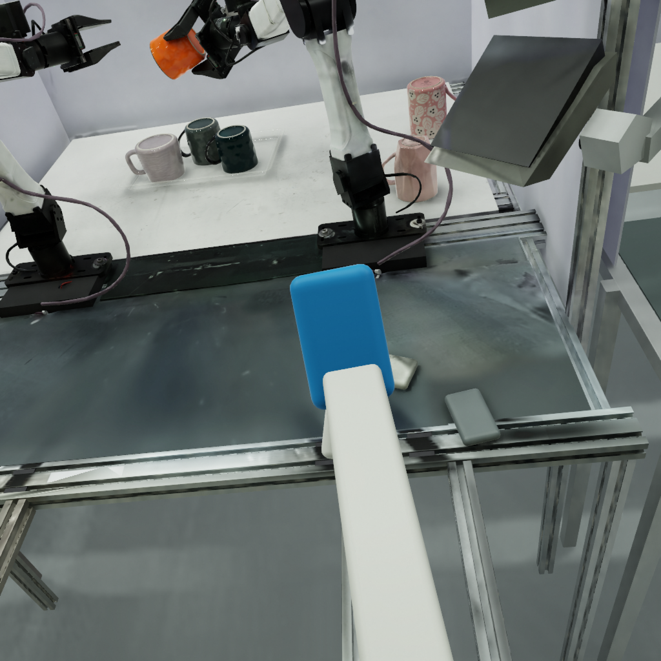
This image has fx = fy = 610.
The distance from the camera to the dark green mug near (229, 142) minus the distance to the grey rectangular block near (469, 422) comes out to sixty-four centimetres.
The z-distance from the camera to the light mauve mug near (159, 147) is one hundred forty-three centimetres.
Measured from the camera, the spot at (351, 587) is twenty-four centimetres away.
Of the spot at (504, 201) and the spot at (299, 457), the one nearer the lens is the spot at (299, 457).
The spot at (116, 201) appears at a camera distance of one hundred forty-five centimetres.
The spot at (231, 297) is at a depth of one hundred eight centimetres.
In this image, the depth of the spot at (449, 434) is roughly seventy-eight centimetres.
